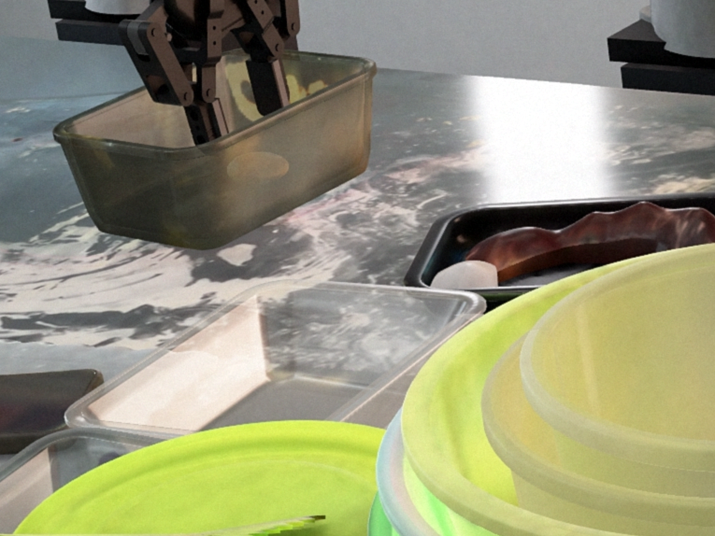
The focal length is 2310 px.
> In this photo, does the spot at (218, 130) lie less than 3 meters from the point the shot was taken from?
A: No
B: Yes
B
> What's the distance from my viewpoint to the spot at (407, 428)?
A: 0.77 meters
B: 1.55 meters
A
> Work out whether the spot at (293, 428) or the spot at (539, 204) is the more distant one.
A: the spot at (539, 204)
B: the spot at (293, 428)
A
